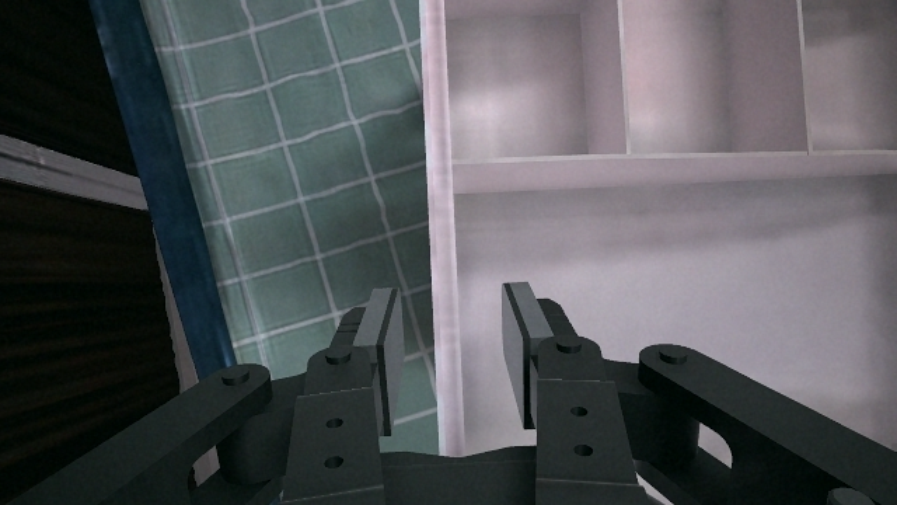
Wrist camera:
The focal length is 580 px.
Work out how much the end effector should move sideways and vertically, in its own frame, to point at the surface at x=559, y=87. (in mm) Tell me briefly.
Go 36 mm right and 60 mm up.
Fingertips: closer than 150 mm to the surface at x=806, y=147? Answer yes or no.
yes
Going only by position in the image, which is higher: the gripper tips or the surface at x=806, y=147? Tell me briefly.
The surface at x=806, y=147 is higher in the image.
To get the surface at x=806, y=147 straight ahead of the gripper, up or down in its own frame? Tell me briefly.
Go up.
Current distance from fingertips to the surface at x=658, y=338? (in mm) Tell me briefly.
My estimate: 72 mm.
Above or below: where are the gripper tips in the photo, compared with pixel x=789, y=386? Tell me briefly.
In the photo, the gripper tips are above pixel x=789, y=386.
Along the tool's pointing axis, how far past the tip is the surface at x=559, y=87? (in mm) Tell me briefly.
Something like 54 mm.
